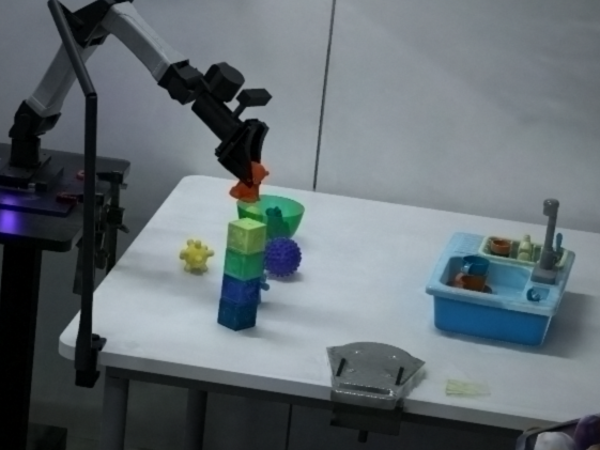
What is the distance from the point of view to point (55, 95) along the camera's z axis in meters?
4.497

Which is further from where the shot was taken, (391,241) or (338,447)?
(338,447)

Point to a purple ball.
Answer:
(283,264)

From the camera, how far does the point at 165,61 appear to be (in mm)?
4326

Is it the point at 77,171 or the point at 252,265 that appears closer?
the point at 252,265

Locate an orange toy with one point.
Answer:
[242,195]

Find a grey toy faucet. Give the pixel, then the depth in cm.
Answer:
[547,277], 439.2 cm

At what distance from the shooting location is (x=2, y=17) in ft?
16.993

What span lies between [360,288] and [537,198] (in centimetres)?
72.0

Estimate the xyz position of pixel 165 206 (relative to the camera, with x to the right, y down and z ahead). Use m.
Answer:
(-0.310, -0.042, 4.948)

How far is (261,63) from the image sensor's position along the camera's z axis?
5108 mm

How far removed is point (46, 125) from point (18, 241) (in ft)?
1.118

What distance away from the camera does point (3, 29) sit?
518.8 centimetres

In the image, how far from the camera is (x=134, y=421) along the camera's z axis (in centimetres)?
544.2

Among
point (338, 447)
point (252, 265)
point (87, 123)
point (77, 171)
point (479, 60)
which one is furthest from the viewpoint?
point (338, 447)

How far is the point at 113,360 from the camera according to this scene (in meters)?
4.066

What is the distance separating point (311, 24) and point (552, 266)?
969 millimetres

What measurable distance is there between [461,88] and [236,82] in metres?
0.923

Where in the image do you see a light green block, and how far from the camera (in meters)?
(242, 232), 4.183 meters

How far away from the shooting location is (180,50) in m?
5.131

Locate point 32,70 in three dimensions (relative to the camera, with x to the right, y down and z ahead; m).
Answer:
(-0.647, -0.375, 5.207)
